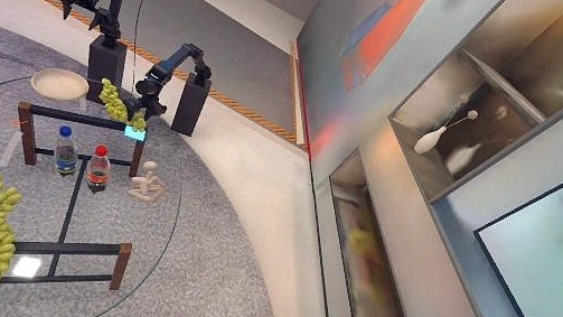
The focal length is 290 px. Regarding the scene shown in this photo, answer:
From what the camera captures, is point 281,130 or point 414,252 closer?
point 414,252

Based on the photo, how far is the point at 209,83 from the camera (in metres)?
1.793

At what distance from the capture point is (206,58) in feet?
8.822

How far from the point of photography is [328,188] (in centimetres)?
197.9

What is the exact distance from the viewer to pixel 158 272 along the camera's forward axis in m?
1.324

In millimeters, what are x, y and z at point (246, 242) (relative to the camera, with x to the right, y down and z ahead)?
(-197, 475, 1643)

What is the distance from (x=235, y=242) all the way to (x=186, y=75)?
1479 millimetres

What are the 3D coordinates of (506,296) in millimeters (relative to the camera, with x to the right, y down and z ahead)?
(695, 425, 897)

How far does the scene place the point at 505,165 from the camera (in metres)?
1.025

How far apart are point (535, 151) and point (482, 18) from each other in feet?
2.266

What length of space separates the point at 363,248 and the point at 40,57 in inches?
89.92

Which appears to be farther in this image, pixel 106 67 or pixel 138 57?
pixel 138 57

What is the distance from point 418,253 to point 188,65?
7.291 ft

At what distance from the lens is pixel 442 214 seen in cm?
118.3

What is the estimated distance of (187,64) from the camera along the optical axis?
97.94 inches

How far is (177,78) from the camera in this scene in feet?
7.532
